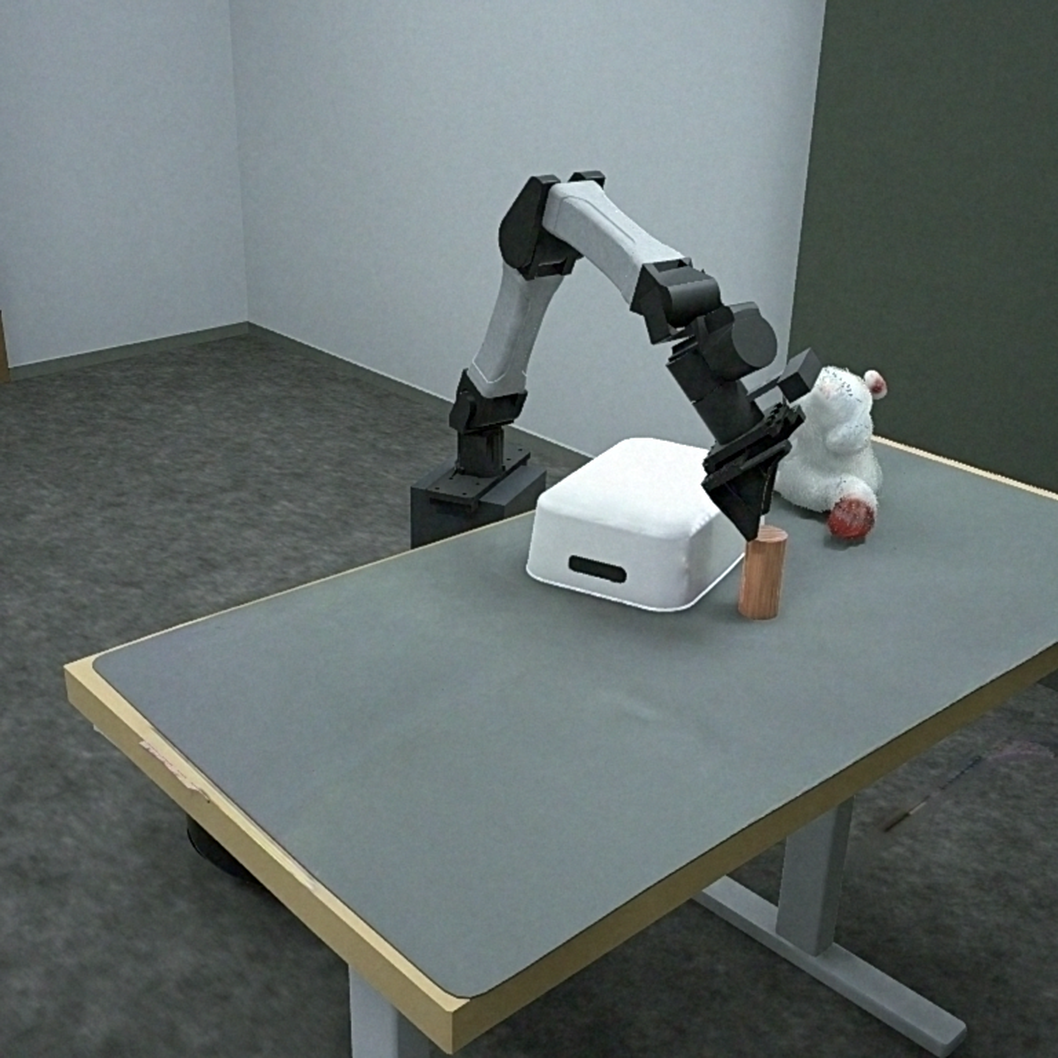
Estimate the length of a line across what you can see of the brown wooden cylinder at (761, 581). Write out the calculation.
Actual size ≈ 10.5 cm
Endpoints: (757, 619), (768, 525)
Apparent size = √((768 - 757)² + (619 - 525)²) = 95 px
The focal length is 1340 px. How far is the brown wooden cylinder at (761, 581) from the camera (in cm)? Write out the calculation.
Distance from the camera = focal length × actual size / apparent size = 1340 × 10.5 / 95 = 148.1 cm
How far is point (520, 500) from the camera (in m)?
1.81
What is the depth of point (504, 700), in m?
1.32
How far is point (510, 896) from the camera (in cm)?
105.4
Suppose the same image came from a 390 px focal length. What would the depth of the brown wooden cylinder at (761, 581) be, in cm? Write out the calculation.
Distance from the camera = focal length × actual size / apparent size = 390 × 10.5 / 95 = 43.1 cm
